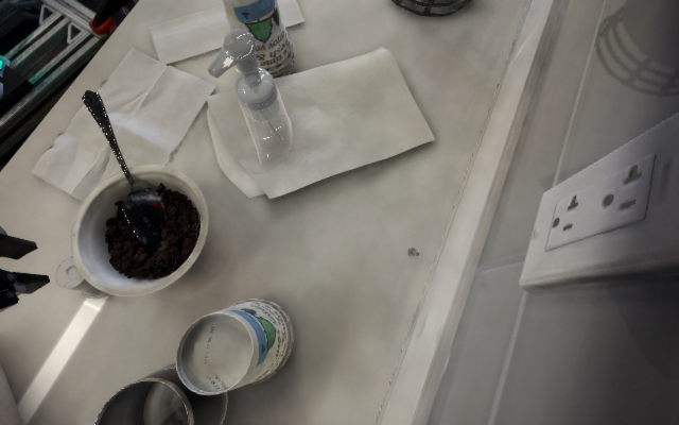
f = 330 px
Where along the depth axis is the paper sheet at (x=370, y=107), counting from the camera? The paper sheet at (x=370, y=107) sits about 47.6 centimetres away.
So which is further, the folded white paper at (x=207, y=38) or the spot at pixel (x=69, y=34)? The spot at pixel (x=69, y=34) is the farther one.
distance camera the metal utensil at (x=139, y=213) About 40.2 centimetres.
